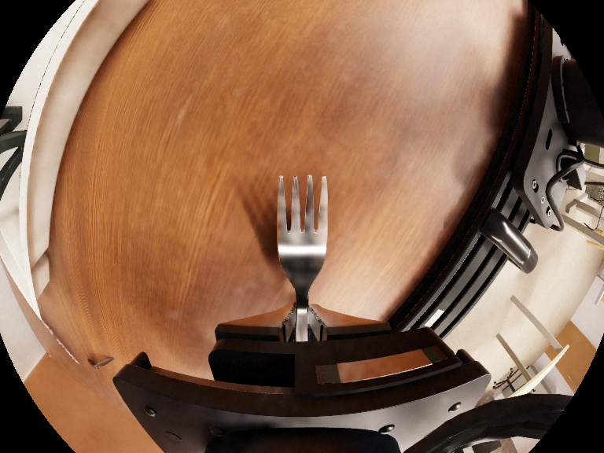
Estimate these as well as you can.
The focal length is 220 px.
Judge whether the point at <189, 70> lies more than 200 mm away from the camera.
no
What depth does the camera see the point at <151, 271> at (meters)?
About 0.140 m.
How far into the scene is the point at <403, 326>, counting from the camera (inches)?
Its depth is about 5.5 in.
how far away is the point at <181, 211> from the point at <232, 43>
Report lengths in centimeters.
Just about 10.4 cm.
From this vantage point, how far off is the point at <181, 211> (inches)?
Approximately 4.9 in.
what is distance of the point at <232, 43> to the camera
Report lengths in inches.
3.4 in, roughly.
